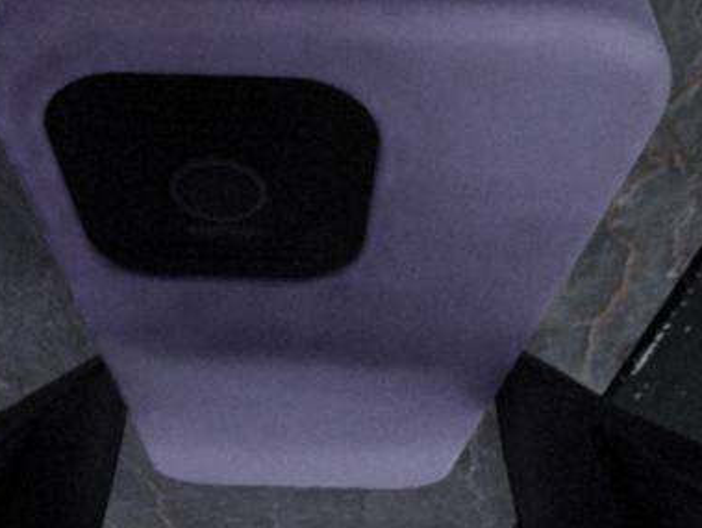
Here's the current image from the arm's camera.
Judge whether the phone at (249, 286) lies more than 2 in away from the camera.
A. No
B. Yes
B
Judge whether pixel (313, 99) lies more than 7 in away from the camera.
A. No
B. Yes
A
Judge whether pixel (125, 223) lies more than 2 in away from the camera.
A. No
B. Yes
B
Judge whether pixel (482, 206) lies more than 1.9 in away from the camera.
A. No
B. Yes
B
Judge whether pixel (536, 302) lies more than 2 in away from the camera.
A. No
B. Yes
B
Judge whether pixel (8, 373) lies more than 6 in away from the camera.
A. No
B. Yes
B
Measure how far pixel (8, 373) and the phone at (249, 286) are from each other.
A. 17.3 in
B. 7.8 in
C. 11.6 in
B
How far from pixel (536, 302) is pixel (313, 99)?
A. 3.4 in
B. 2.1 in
B
